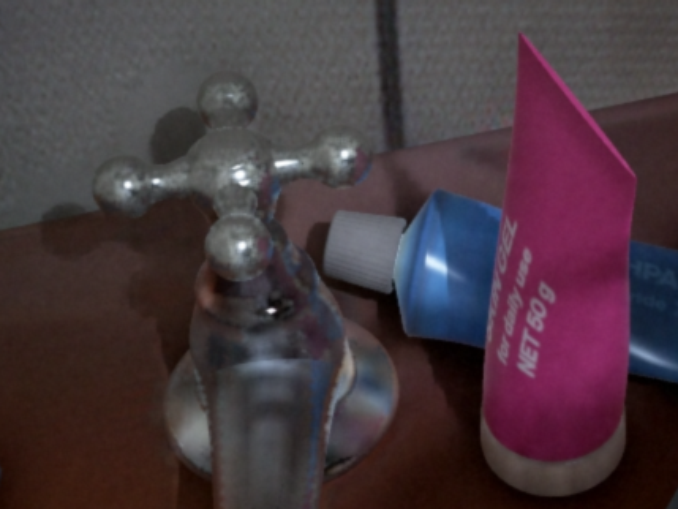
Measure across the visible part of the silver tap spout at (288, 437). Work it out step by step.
Actual span ≈ 4.7 cm
Opposite edges: (162, 401), (364, 459)
Span in pixels = sqrt((364 - 162)^2 + (459 - 401)^2) = 210 px
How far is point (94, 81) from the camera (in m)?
0.42
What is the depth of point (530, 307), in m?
0.37
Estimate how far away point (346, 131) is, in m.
0.37
